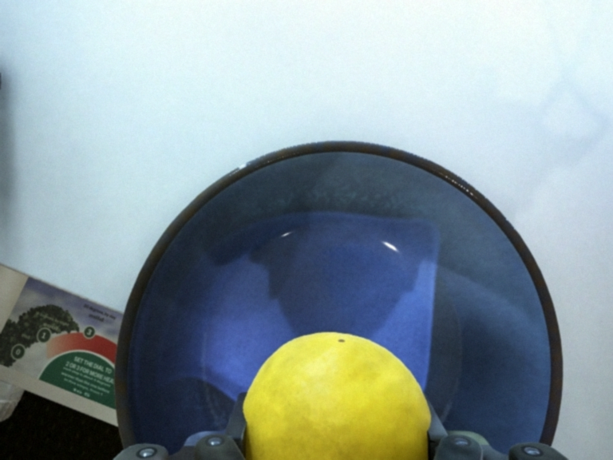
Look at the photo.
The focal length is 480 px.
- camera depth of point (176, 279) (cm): 21
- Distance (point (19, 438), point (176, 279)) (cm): 98
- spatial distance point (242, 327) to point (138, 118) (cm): 13
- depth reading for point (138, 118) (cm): 26
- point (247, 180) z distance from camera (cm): 20
